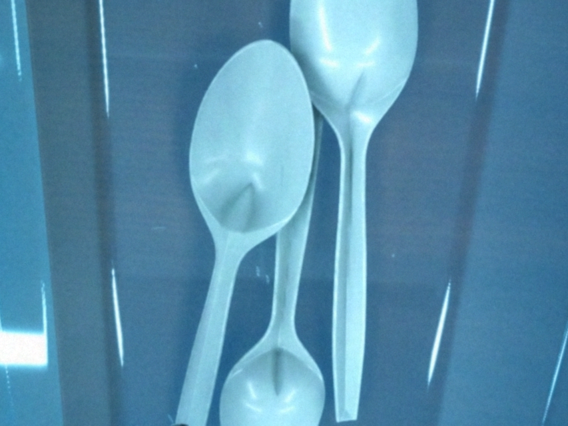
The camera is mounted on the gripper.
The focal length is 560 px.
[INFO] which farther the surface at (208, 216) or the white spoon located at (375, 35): the surface at (208, 216)
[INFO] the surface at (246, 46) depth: 14.8cm
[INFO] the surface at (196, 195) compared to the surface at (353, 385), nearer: the surface at (196, 195)
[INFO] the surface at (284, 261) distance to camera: 18.1cm
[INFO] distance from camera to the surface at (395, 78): 15.9cm
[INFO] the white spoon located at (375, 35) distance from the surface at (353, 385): 11.8cm
